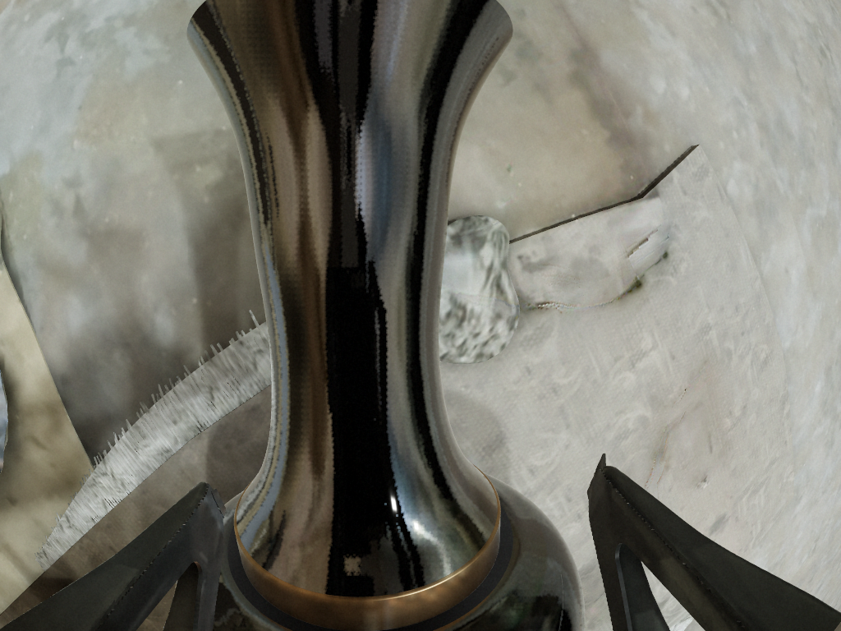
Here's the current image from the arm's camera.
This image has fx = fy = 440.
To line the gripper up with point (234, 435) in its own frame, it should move 12.8 cm to the left and 13.6 cm down.
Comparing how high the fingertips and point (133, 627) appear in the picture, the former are higher.
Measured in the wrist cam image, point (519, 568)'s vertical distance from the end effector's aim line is 8.9 cm down.
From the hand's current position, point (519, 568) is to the right.
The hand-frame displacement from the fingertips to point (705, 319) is 28.0 cm to the right, 8.8 cm down and 23.0 cm forward.
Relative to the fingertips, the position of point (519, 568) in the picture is lower.
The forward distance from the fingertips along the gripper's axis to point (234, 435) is 15.5 cm.
